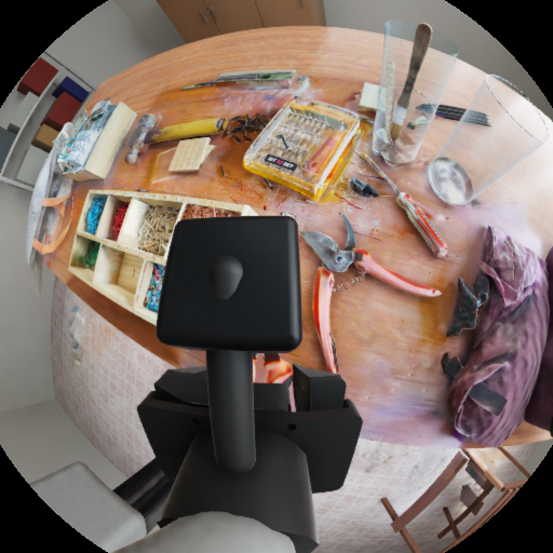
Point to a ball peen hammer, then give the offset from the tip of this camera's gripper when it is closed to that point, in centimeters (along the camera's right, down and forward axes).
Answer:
[146,125], offset (-21.8, -34.9, 10.5)

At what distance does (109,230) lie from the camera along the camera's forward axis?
0.850 feet

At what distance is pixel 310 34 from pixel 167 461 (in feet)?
2.122

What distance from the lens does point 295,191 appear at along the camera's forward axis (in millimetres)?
239

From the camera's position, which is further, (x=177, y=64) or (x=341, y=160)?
(x=177, y=64)

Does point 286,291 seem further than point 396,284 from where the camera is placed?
No

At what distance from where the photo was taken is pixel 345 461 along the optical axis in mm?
79

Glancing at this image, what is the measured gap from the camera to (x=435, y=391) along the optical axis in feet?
0.612

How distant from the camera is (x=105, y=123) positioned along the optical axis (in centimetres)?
28.4

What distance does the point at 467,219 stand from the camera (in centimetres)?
19.3

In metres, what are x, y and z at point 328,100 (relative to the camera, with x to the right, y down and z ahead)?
(0.074, -0.248, 0.241)

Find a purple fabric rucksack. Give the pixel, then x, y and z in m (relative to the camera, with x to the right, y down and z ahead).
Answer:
(521, 334), at (0.270, 0.064, 0.132)

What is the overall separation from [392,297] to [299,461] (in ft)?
0.615

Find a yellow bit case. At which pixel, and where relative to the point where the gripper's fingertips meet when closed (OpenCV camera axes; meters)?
(311, 124), offset (0.055, -0.256, 0.035)

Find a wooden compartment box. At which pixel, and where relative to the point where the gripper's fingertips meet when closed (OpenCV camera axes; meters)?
[112, 282], offset (-0.225, -0.072, 0.085)

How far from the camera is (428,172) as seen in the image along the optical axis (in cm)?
20.3

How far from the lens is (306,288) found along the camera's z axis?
23.0cm

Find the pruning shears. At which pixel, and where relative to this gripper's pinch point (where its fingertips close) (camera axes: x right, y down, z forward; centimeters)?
[319,244], offset (5.7, -11.2, 3.9)

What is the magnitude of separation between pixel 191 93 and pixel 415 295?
488 millimetres

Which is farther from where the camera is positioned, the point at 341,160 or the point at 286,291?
the point at 341,160

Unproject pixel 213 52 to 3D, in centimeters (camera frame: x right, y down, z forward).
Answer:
(-14.5, -51.4, 31.0)

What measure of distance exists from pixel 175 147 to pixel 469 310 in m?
0.456

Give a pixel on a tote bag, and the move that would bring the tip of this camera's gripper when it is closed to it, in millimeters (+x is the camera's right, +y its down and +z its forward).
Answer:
(56,194), offset (-578, -300, 181)
